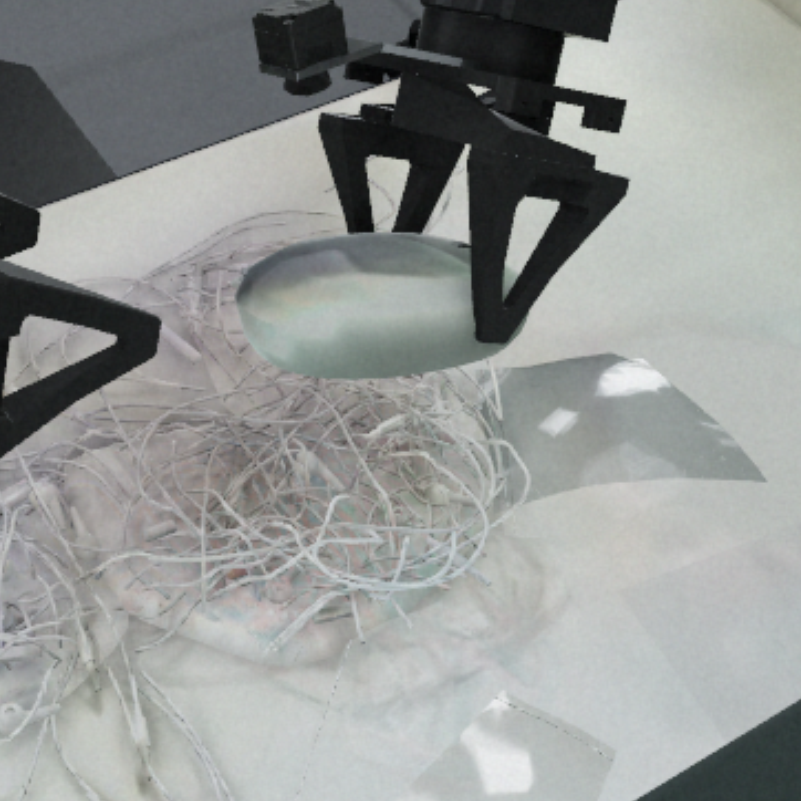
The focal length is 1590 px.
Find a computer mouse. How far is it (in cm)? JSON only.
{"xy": [317, 324], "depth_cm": 58.8}
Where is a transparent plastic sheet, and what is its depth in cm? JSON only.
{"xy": [622, 399], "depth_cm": 75.1}
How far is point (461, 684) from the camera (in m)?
0.683
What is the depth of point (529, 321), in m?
0.828
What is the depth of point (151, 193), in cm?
87.8
